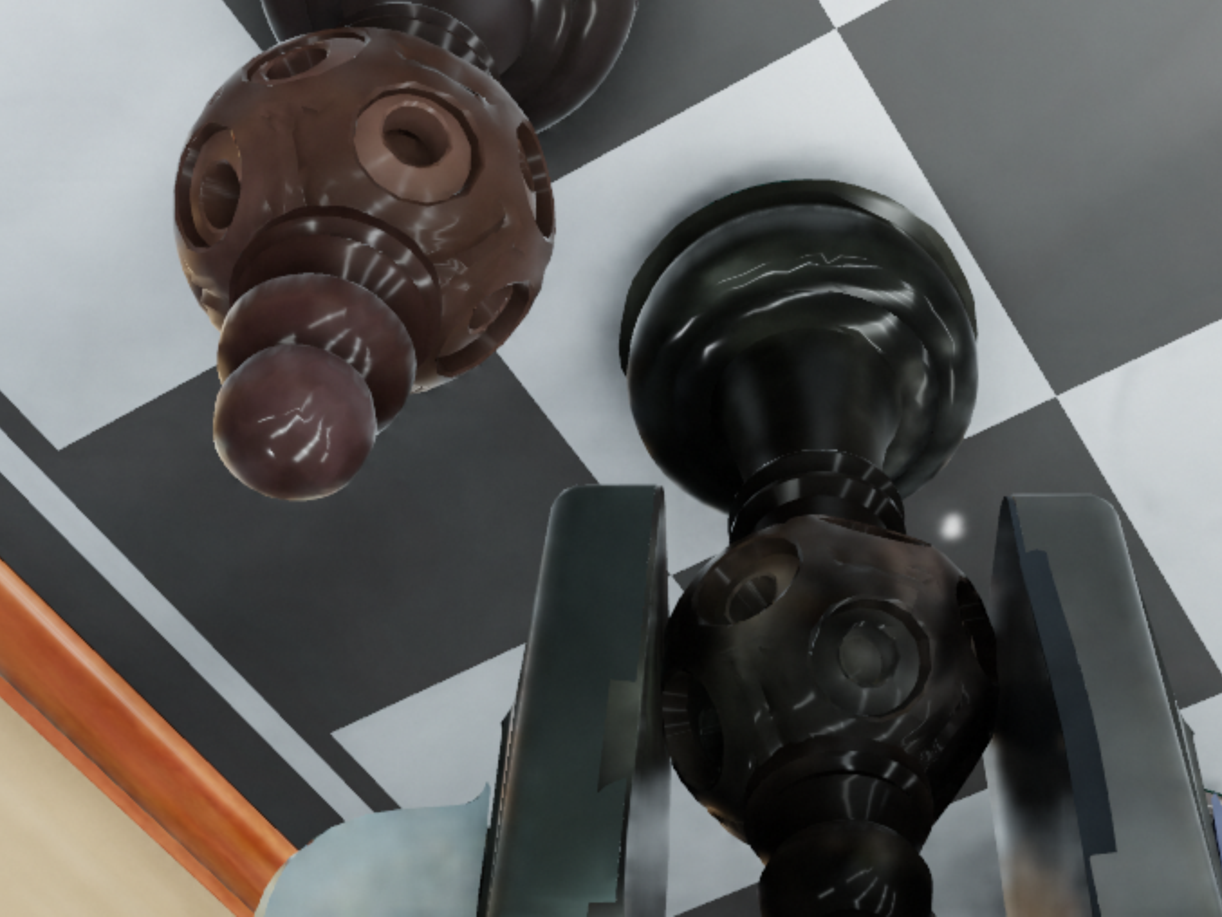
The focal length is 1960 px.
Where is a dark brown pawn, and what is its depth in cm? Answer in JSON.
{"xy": [338, 235], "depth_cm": 9.9}
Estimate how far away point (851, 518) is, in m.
0.129
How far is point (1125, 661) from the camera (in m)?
0.108
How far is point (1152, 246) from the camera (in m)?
0.161
